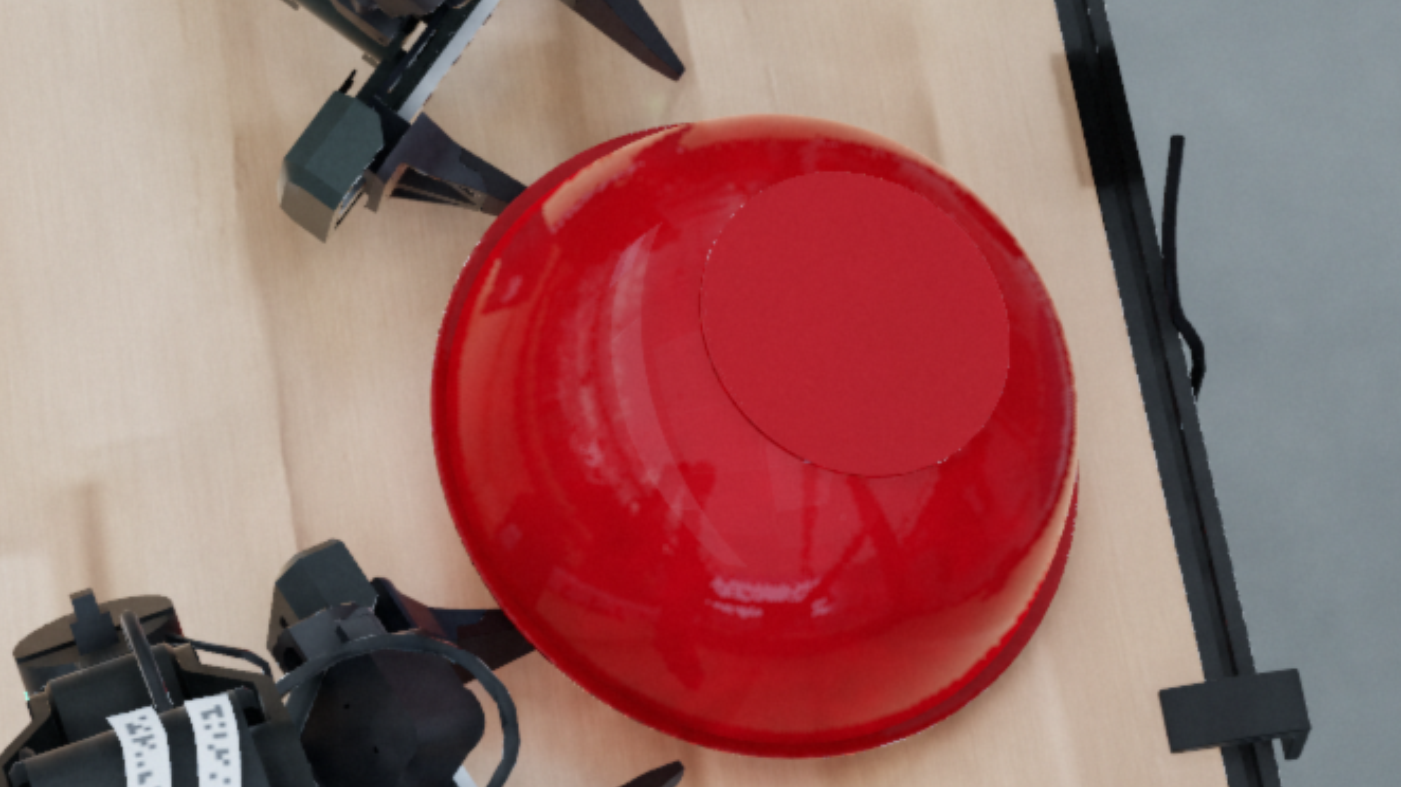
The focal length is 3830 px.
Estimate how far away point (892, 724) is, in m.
1.429
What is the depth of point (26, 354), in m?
1.498
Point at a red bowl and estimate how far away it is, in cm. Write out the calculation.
Position in the image: (885, 411)
Edges: (431, 436), (1078, 436)
Apparent size = 1078 − 431 = 647 px
Actual size ≈ 23.7 cm
Distance = focal length × actual size / apparent size = 3830 × 23.7 / 647 = 140.3 cm
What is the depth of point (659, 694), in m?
1.396
